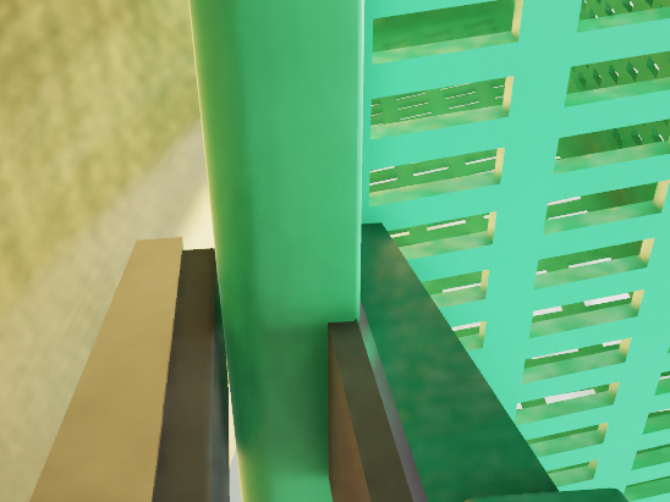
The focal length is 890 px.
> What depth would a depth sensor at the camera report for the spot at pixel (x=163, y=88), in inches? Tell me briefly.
The camera is 10.8 inches from the spot at pixel (x=163, y=88).
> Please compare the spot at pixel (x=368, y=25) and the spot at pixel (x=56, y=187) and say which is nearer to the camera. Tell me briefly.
Going with the spot at pixel (x=368, y=25).
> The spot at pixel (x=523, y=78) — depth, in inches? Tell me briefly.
Depth: 2.9 inches.
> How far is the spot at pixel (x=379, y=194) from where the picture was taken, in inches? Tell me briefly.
That's 3.1 inches.
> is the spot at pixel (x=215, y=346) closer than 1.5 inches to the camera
No
